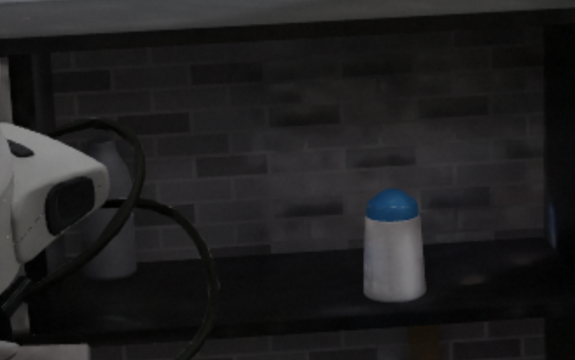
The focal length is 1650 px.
Q: Which object has the greater depth, the point at (399, 238) or the point at (11, 140)?
a. the point at (399, 238)
b. the point at (11, 140)
A: a. the point at (399, 238)
Q: When you look at this photo, can you tell me which of the two, the point at (20, 352) or the point at (366, 289), is positioned farther away from the camera that took it?
a. the point at (20, 352)
b. the point at (366, 289)
A: b. the point at (366, 289)
Q: the depth at the point at (9, 299)?
a. 0.69 meters
b. 0.47 meters
c. 0.21 meters
d. 0.31 meters
A: a. 0.69 meters
Q: How far does the point at (367, 268) lie from the point of view of this shot?
a. 0.91 meters
b. 1.50 meters
c. 0.55 meters
A: a. 0.91 meters
Q: Please report the distance between the lens and the point at (98, 152).
a. 0.95 meters
b. 0.48 meters
c. 0.24 meters
A: a. 0.95 meters
Q: Judging from the image, how far is the point at (367, 268) from the point at (20, 352)?
a. 0.21 meters
b. 0.31 meters
c. 0.46 meters
A: b. 0.31 meters
